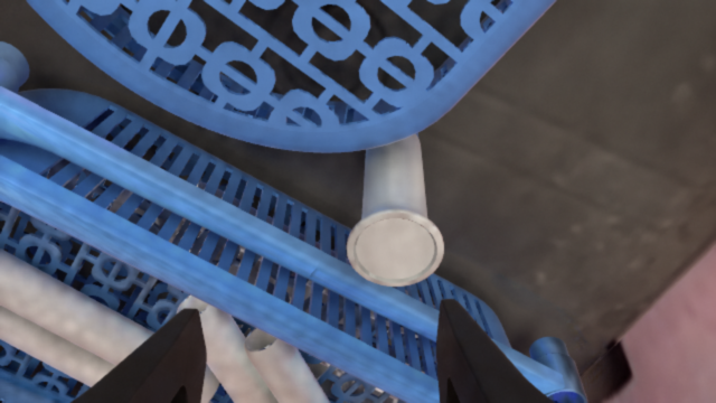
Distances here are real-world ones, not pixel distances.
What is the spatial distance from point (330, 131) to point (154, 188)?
0.068 m

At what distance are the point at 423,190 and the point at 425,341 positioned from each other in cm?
8.1

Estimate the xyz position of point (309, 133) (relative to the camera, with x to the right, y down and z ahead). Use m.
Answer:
(-0.016, -0.022, 0.206)

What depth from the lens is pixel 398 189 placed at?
0.207 meters

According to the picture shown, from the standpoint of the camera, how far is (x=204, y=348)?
126 millimetres

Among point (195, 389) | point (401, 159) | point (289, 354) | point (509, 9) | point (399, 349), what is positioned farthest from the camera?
point (289, 354)

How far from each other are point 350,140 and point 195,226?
71mm

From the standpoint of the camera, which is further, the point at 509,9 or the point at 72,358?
the point at 72,358

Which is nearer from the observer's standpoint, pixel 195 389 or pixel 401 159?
pixel 195 389

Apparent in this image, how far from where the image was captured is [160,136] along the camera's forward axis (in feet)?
0.901

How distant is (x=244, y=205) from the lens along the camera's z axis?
10.10 inches

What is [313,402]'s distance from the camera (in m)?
0.294

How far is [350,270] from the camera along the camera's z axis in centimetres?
24.6

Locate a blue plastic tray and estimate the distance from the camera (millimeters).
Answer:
[298, 132], 206 millimeters

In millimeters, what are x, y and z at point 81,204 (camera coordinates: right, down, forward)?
(-86, 1, 193)

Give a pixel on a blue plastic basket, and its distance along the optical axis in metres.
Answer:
[62,124], 0.212 metres

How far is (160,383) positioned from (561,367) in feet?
0.749

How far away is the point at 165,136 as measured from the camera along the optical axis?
0.265 m

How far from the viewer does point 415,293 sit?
282 millimetres
